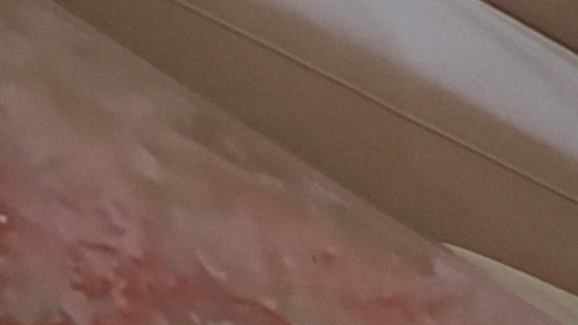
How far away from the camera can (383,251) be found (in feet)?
2.21

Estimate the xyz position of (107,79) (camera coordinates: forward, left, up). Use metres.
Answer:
(0.629, 0.090, 0.041)

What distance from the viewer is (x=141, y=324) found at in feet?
1.70

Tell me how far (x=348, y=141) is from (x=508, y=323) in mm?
138

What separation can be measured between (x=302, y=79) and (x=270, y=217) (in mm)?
75

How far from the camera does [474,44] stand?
0.62 metres

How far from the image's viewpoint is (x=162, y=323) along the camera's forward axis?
1.730 feet

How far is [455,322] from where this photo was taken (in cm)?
66.7

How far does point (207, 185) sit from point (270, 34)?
0.08 meters

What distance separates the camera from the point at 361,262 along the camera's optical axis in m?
0.65

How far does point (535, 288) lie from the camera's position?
2.366 ft

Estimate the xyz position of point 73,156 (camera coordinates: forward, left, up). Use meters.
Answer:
(0.569, 0.097, 0.003)

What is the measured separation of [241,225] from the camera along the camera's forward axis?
61.1 centimetres

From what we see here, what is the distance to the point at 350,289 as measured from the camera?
0.63 meters

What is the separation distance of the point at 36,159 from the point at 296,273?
139mm

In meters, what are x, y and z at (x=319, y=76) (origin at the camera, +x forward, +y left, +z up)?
(0.649, -0.016, 0.044)

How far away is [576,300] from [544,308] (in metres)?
0.02
